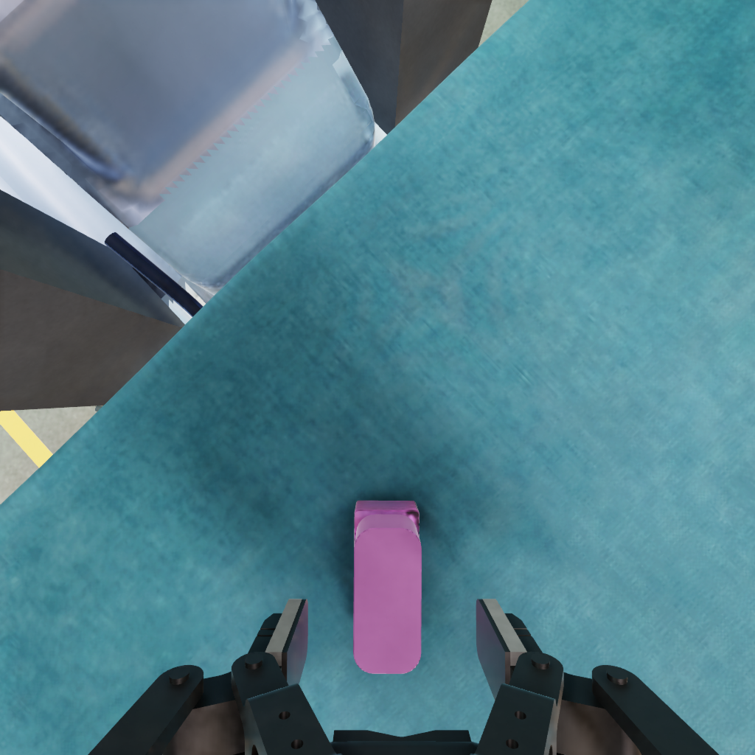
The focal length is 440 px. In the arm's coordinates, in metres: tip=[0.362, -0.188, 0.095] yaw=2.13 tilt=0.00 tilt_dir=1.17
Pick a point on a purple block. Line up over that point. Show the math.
Purple block: pixel (374, 547)
Spot straight below the gripper: (390, 605)
Gap right in the image ≈ -0.007 m
Gap up in the image ≈ 0.024 m
Image right, in the arm's axes = (cos(yaw), sin(yaw)) = (cos(2.13), sin(2.13)) = (-0.531, 0.848)
Image up, in the arm's axes = (-sin(yaw), cos(yaw)) = (-0.848, -0.531)
Move = gap right × image right + gap up × image up = -0.007 × (-0.531, 0.848) + 0.024 × (-0.848, -0.531) = (-0.017, -0.019) m
Target = tip + move = (0.362, -0.188) + (-0.017, -0.019) = (0.345, -0.207) m
Distance to move = √((-0.017)² + (-0.019)²) = 0.025 m
Lined up before moving (within 0.02 m)? 0.025 ≥ 0.02, so no
